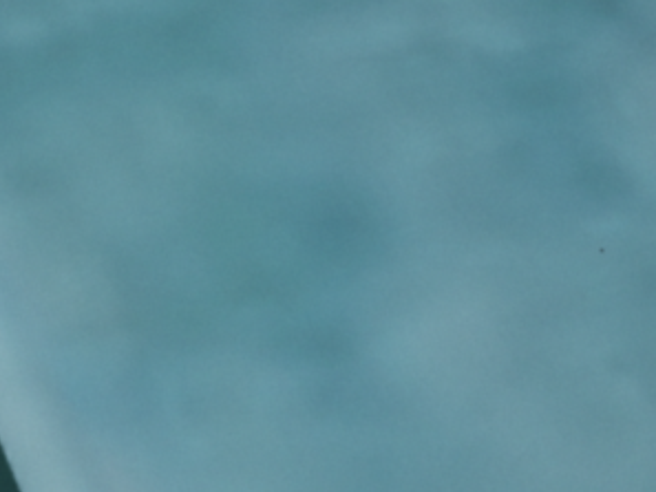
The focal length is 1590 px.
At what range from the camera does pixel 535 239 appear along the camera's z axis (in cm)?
21.1

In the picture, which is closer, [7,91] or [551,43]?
[7,91]

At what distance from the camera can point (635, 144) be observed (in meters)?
0.230

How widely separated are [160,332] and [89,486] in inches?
0.95

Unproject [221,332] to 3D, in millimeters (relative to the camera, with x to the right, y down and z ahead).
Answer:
(-13, 10, 187)

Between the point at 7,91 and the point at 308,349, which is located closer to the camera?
the point at 308,349

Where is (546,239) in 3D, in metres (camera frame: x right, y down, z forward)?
(0.029, -0.001, 0.212)

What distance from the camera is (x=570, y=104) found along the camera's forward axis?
0.766 feet

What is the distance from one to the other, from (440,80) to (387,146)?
1.8 centimetres

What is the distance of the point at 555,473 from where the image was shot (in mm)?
183

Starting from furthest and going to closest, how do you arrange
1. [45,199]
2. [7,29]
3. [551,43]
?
[551,43] > [7,29] > [45,199]

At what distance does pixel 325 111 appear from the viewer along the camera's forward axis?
22.0cm

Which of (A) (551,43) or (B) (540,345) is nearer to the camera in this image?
(B) (540,345)

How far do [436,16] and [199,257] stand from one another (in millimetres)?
67

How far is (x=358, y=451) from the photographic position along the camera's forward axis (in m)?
0.179

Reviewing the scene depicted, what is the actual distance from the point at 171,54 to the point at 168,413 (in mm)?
64

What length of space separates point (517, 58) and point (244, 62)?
0.042 meters

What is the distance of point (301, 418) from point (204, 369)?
1.3cm

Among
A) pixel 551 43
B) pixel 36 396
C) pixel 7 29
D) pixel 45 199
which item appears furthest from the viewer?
pixel 551 43

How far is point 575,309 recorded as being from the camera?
203 mm

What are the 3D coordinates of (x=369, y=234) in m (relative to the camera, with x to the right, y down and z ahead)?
(0.005, -0.001, 0.205)

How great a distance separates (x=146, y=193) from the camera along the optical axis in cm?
20.1

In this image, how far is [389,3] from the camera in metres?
0.242
